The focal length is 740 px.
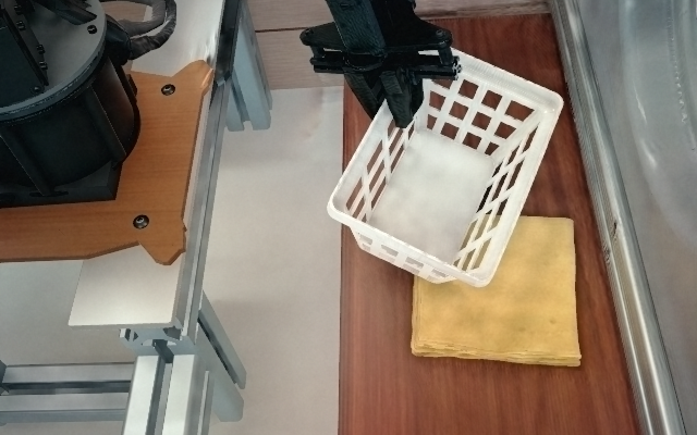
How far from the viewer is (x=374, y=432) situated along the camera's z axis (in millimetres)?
435

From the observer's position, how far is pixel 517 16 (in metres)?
0.622

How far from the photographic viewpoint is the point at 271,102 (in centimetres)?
69.7

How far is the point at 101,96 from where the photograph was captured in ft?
1.294

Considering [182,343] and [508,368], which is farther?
[508,368]

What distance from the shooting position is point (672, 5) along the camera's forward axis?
1.475 feet

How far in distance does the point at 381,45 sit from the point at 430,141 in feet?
0.388

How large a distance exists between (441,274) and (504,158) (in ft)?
0.315

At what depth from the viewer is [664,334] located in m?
0.405

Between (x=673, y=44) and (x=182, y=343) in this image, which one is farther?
(x=673, y=44)

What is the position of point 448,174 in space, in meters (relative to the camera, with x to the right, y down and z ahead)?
(0.069, -0.030, 0.513)

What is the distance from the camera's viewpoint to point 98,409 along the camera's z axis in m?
0.521

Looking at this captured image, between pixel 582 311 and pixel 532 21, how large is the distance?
10.59 inches

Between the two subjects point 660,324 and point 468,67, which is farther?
point 468,67

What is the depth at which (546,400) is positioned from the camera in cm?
43.6

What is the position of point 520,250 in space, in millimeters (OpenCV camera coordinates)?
(112, 22, 485)

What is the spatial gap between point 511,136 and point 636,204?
0.099 meters
